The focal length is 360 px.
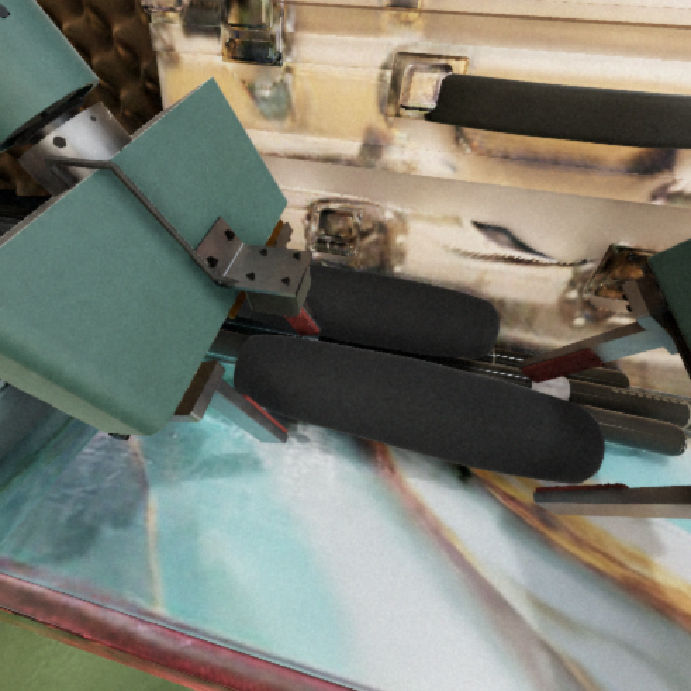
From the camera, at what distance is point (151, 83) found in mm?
273

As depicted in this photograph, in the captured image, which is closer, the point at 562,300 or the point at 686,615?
the point at 686,615

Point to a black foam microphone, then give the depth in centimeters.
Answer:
(268, 372), 22.2 centimeters

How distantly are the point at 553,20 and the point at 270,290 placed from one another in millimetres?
195

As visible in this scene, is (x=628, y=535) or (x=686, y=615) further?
(x=628, y=535)

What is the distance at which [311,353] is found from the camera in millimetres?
226

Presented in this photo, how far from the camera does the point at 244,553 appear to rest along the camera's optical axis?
0.187 metres

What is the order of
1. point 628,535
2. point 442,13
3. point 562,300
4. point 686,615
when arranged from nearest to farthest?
point 442,13 → point 686,615 → point 628,535 → point 562,300

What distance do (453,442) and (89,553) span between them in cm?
19.2

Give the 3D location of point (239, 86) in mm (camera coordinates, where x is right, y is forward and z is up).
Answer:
(-67, 205, 163)

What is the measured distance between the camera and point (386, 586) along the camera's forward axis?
18.8 cm

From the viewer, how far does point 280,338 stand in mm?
238

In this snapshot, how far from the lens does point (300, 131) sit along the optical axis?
0.714 feet

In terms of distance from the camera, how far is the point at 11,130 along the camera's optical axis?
0.096 meters

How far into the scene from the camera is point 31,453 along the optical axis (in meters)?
0.206

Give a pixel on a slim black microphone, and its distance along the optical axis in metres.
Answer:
[652,434], 0.263 metres

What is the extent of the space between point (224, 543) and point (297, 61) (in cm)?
26.6

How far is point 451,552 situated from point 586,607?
6.1cm

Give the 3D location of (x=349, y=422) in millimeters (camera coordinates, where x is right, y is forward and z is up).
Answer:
(1, 222, -44)
